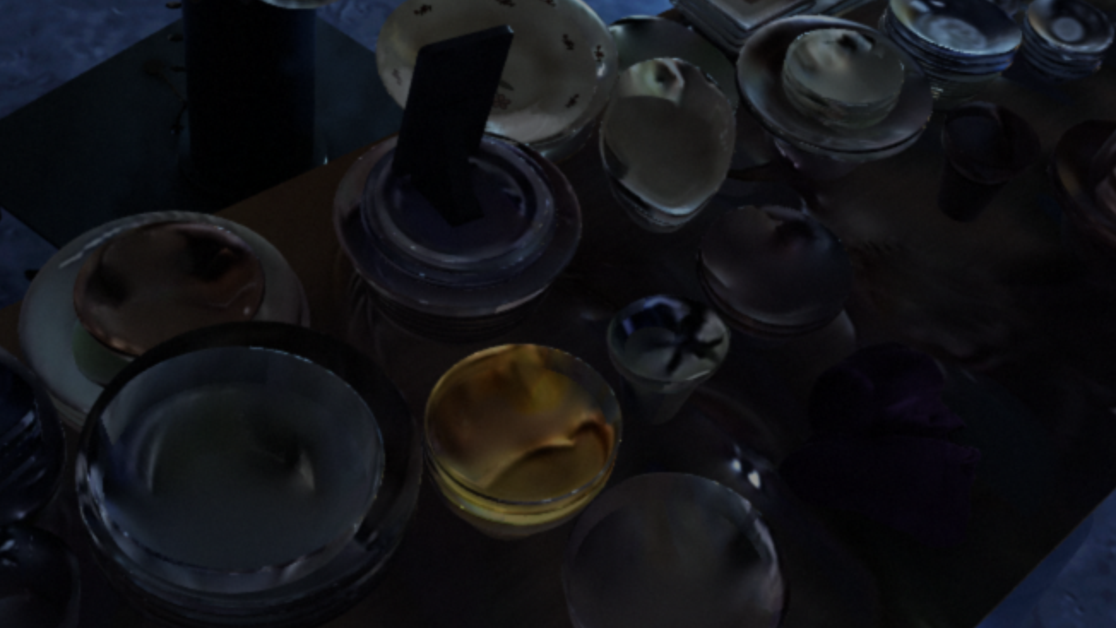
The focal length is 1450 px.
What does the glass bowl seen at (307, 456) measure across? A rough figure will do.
18 cm wide.
